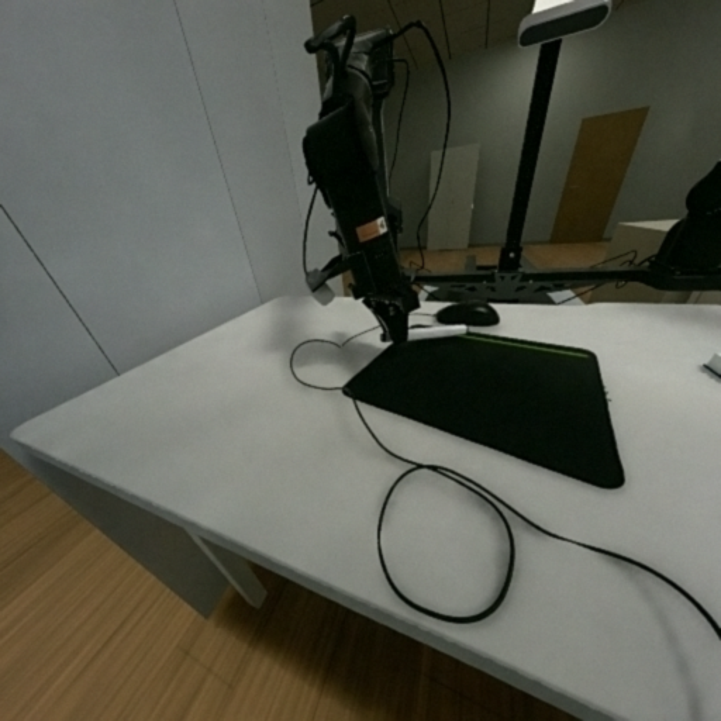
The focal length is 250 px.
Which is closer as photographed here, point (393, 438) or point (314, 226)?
point (393, 438)

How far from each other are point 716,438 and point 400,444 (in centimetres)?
28.1

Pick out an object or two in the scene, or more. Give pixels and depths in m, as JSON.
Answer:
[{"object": "black mouse", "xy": [482, 310], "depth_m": 0.450}, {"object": "cable", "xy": [386, 500], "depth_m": 0.194}]

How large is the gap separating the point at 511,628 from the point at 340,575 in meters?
0.100

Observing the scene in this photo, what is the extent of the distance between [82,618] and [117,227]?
1.102m

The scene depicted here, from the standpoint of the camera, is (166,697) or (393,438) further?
(166,697)

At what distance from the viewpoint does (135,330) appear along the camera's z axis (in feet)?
1.546

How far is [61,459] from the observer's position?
27.1 centimetres

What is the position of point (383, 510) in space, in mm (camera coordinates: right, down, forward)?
(18, 115, 191)

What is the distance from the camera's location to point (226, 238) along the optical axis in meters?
0.633

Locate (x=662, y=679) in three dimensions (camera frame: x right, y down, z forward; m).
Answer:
(0.143, 0.151, 0.118)

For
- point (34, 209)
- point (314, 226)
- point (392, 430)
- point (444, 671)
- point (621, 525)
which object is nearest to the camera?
point (621, 525)

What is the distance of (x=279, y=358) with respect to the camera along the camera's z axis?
42.8cm

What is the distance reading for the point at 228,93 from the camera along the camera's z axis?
61.6 cm

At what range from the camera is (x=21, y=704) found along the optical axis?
1.976ft

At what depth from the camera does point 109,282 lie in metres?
0.428

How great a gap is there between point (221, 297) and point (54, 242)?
0.289 metres

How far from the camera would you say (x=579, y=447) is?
22.5cm
